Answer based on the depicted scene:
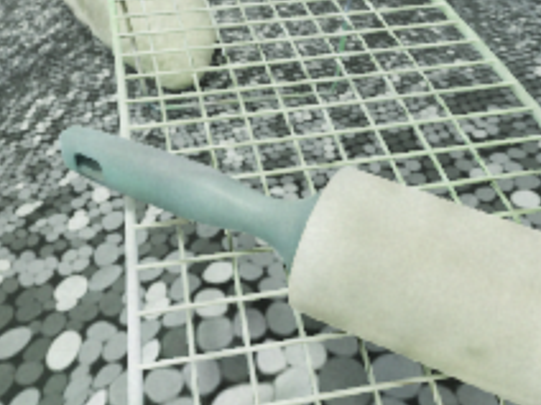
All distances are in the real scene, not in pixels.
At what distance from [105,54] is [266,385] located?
0.54m

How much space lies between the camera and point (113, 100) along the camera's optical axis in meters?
0.64

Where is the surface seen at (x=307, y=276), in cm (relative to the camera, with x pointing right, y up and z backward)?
(1.3, -2.9, -17.0)

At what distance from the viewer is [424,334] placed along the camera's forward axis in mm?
156

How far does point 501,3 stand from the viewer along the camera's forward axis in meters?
0.75

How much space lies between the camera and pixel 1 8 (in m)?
0.84

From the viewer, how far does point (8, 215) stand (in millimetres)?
505

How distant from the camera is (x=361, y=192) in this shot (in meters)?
0.17

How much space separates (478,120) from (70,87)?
1.635 ft

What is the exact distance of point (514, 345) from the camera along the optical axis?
0.14m

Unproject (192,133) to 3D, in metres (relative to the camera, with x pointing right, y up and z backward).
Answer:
(-0.090, 0.068, -0.589)

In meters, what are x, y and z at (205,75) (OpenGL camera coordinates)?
(-0.083, 0.150, -0.674)

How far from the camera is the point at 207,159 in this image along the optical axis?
0.56 m

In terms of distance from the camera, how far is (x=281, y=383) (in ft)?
1.09
